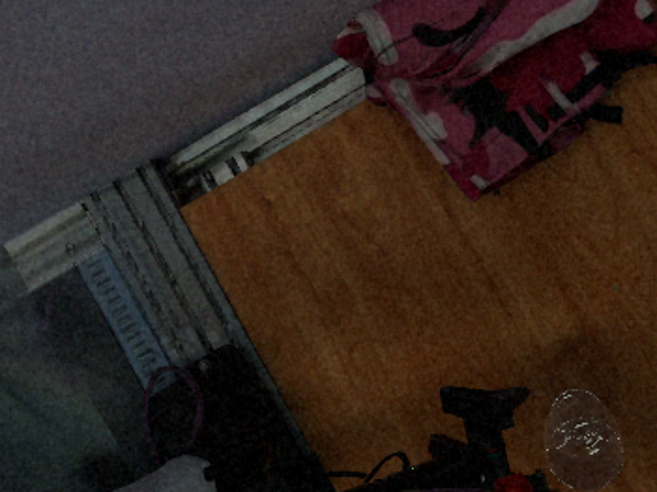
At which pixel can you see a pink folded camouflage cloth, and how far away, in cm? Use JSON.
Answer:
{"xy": [506, 68], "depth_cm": 84.4}

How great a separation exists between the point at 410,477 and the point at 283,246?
0.335 meters

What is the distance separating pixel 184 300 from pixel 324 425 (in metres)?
0.202

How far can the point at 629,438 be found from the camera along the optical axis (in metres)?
0.897

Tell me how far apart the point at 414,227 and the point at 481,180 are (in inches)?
3.91

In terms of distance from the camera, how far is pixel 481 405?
2.251 ft

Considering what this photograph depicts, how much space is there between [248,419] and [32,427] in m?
0.269

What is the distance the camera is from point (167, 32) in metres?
0.564

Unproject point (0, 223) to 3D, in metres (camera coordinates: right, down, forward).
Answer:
(-0.318, -0.022, 0.898)

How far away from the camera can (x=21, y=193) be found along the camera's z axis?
2.662 feet

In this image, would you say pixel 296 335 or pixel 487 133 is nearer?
pixel 487 133

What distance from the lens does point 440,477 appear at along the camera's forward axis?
686 millimetres

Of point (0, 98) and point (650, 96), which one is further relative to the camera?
point (650, 96)

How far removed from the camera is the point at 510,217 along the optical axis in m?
0.897

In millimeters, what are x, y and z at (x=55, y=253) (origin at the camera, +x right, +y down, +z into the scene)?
(-296, 8, 1000)

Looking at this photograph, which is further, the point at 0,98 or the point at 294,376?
the point at 294,376

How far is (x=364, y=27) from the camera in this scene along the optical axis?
788 mm

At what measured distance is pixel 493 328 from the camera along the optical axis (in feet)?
2.997
